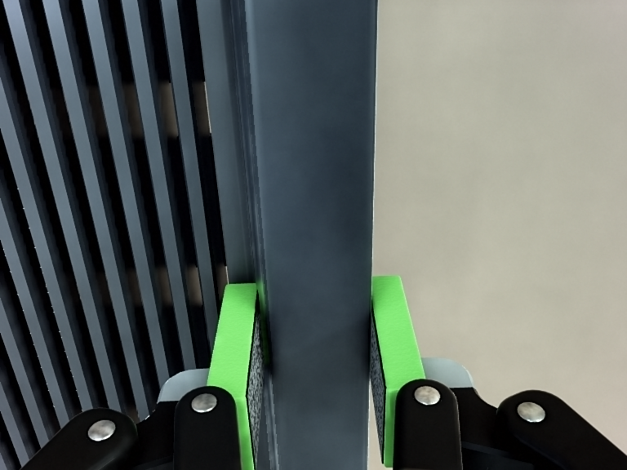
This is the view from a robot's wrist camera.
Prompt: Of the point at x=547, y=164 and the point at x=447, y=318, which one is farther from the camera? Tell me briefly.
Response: The point at x=447, y=318 is further.

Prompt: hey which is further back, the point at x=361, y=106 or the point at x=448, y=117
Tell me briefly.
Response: The point at x=448, y=117 is the farther one.

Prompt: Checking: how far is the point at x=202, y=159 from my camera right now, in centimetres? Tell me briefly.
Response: 14.8cm from the camera.

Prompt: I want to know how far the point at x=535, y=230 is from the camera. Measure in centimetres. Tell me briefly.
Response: Looks like 23.0cm.

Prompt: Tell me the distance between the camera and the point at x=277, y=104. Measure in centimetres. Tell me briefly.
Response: It's roughly 12.2cm from the lens.

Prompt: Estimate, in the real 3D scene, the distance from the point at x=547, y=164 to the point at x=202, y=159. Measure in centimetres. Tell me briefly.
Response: Just about 12.8cm.

